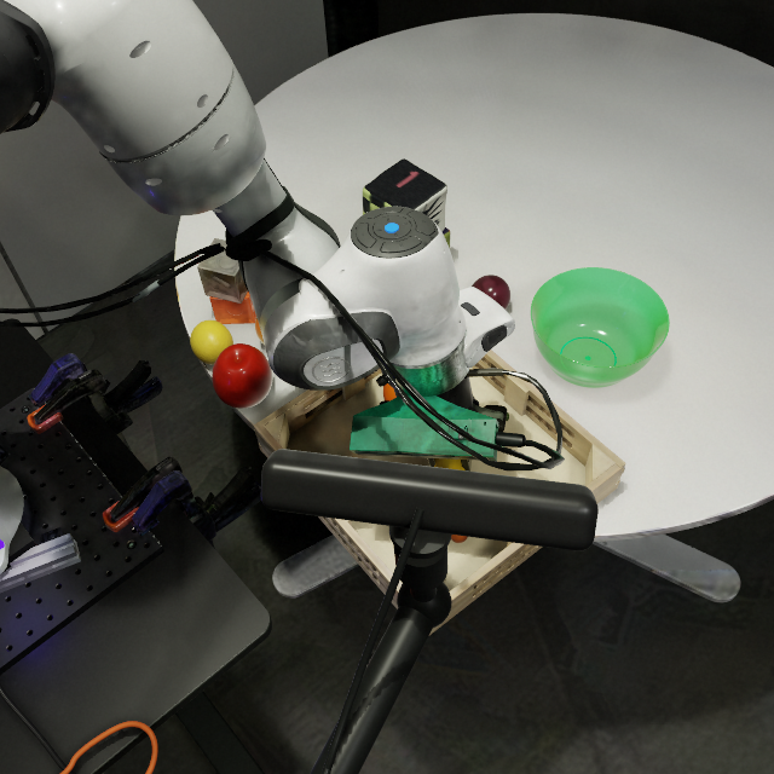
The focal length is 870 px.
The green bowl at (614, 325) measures 15.4 cm across.
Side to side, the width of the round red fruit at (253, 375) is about 7.4 cm.
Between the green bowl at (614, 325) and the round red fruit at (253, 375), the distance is 45.2 cm.
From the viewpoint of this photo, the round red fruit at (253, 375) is 105.4 cm away.
